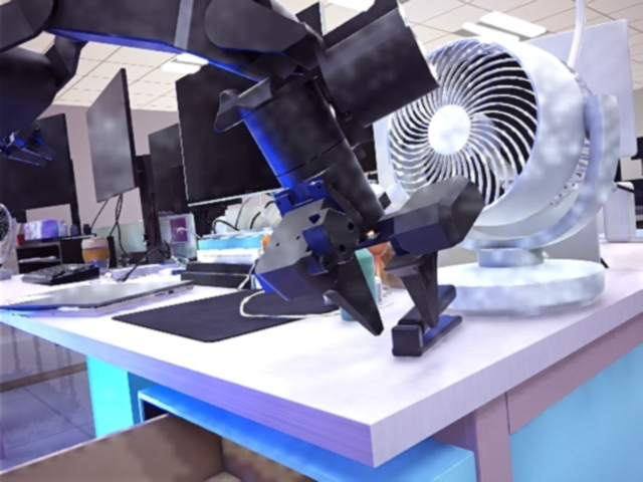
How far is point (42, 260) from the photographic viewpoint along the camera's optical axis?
194.5 centimetres

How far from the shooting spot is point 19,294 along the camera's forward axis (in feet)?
4.24

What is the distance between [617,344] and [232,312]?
458 mm

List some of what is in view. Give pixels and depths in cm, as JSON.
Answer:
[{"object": "black desk mat", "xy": [211, 328], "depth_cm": 59.6}, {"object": "gray laptop", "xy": [84, 301], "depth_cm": 83.0}, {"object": "black keyboard", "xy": [60, 278], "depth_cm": 146.2}, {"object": "monitor", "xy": [112, 125], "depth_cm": 161.9}]

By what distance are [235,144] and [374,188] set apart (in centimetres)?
37.0

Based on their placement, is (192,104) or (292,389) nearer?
(292,389)

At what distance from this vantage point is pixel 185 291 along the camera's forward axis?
97.2 cm

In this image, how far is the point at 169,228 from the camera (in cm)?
172.7

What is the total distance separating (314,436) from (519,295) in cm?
26.7

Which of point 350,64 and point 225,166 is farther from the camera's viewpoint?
point 225,166

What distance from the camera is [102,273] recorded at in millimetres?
1629

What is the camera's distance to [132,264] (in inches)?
73.75

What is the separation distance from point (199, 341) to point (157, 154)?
1.58 m

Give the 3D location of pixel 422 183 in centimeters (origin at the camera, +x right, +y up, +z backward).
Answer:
(12.4, 7.1, -64.4)

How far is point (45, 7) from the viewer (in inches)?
16.32

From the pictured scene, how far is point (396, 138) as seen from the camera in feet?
1.96

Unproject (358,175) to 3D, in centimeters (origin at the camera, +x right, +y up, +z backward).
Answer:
(2.6, 4.6, -36.9)

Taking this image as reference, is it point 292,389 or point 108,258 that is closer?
point 292,389
